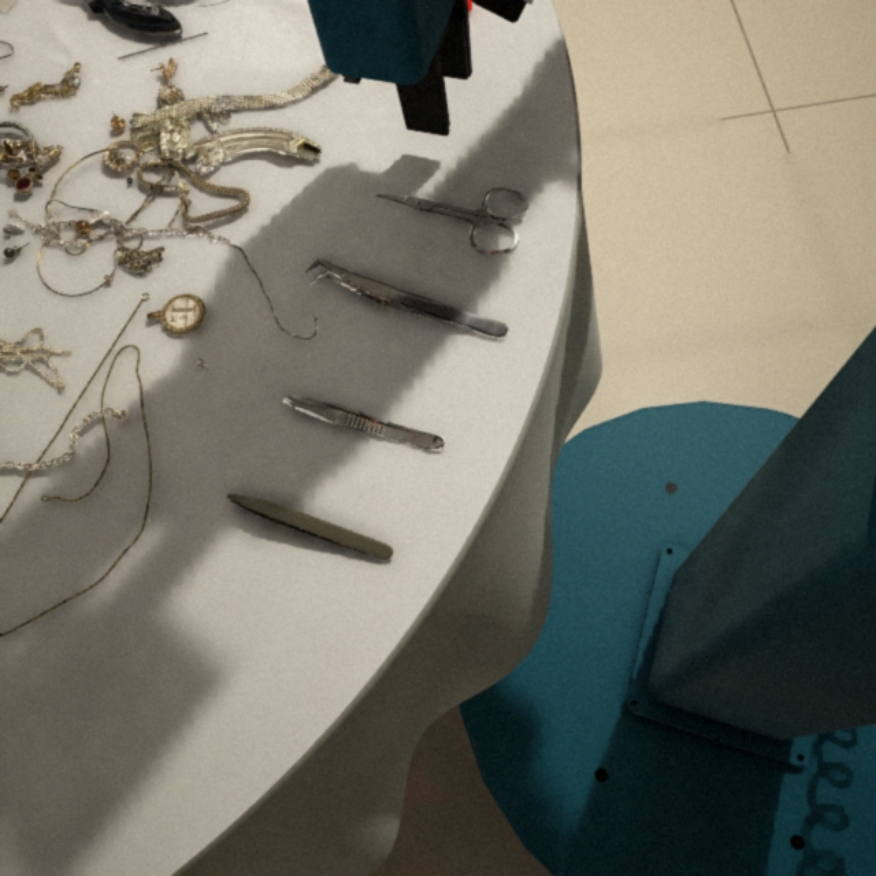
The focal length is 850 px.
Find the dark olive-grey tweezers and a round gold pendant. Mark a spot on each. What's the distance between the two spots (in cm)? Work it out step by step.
Dark olive-grey tweezers: at (282, 516), depth ≈ 41.3 cm
Round gold pendant: at (190, 308), depth ≈ 47.1 cm
Difference across the image ≈ 12.6 cm
Depth difference = 47.1 - 41.3 = 5.8 cm
Total distance = sqrt(difference across the image^2 + depth difference^2) = sqrt(12.6^2 + 5.8^2) = 13.9 cm
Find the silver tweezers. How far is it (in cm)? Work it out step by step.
Pixel: (360, 418)
Opposite edges: (284, 397), (443, 447)
Apparent size = sqrt((443 - 284)^2 + (447 - 397)^2) = 167 px
Real size ≈ 8.7 cm
Distance = focal length * real size / apparent size = 850 * 8.7 / 167 = 44.3 cm
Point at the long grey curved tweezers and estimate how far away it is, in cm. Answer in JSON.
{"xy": [392, 293], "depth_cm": 45.9}
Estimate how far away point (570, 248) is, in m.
0.472
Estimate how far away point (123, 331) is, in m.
0.472
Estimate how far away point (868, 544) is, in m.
0.338
